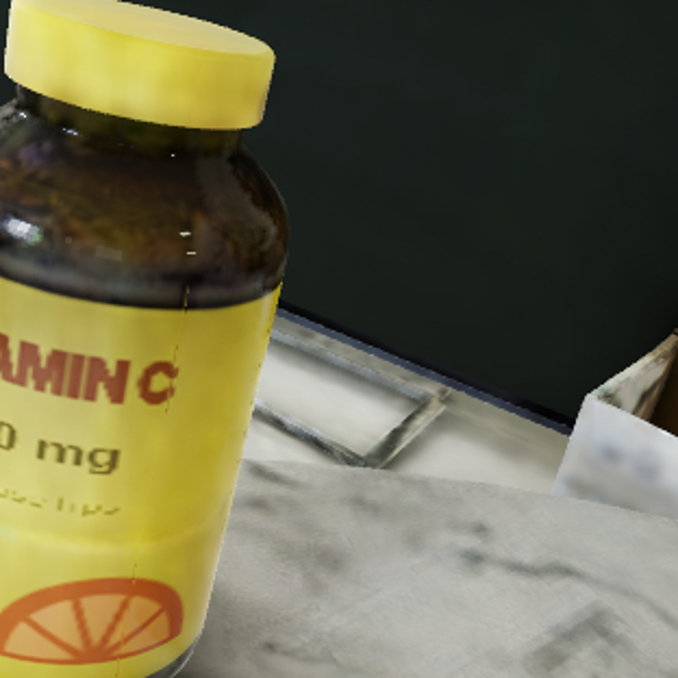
does the spot at pixel (203,648) exceed 65cm in distance from the camera
1) No
2) Yes
Answer: 1)
does the yellow jar at (81,387) exceed 10cm in distance from the camera
1) No
2) Yes
Answer: 2)
does the spot at pixel (344,255) exceed 47cm in distance from the camera
1) No
2) Yes
Answer: 2)
